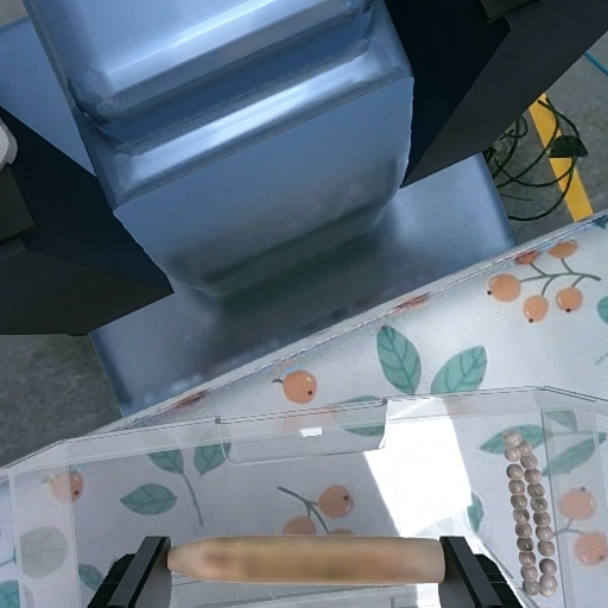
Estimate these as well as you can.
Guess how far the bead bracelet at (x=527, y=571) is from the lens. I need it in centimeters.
Around 22.5 cm

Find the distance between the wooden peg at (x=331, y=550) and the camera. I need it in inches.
Around 6.4 in

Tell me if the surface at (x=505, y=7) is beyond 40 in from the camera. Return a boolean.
False

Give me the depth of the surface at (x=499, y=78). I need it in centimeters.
Around 48.7 cm

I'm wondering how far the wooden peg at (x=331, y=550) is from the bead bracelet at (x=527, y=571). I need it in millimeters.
Around 108 mm

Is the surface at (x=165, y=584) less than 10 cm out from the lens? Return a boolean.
False

